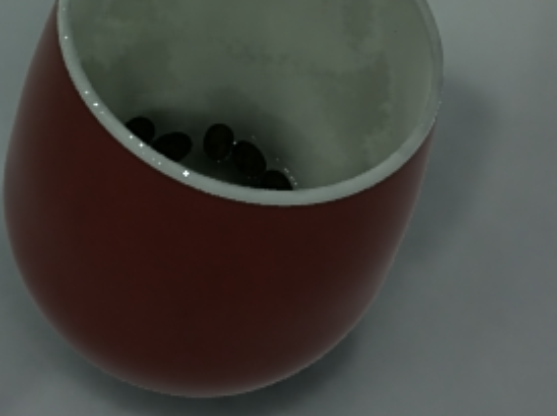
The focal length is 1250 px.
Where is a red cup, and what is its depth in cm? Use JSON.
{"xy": [244, 175], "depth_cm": 32.6}
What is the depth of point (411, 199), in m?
0.25
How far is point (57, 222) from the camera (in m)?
0.25
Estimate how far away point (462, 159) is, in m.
0.35
